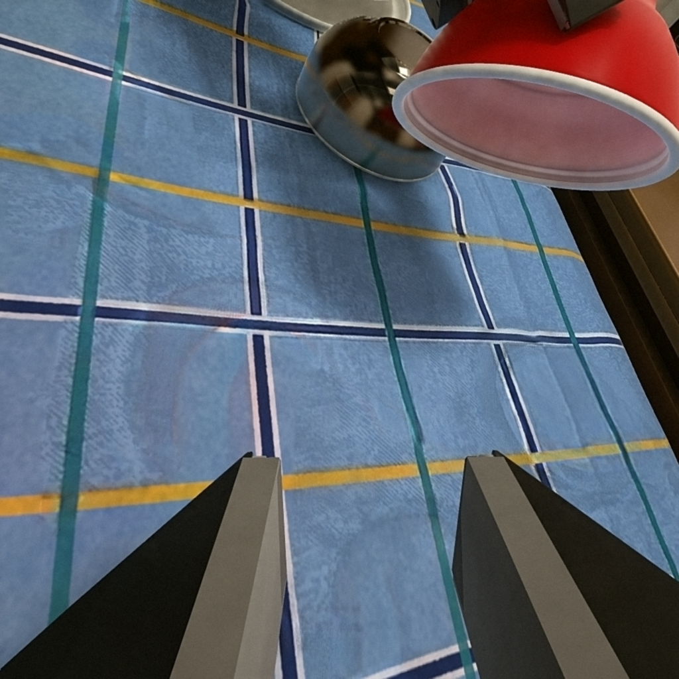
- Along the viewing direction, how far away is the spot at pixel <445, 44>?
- 16.5 cm
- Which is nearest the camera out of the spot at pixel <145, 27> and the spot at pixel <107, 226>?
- the spot at pixel <107, 226>
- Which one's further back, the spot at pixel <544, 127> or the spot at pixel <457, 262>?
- the spot at pixel <457, 262>
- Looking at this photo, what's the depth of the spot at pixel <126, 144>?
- 25.0 cm
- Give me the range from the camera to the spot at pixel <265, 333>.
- 23.3 cm
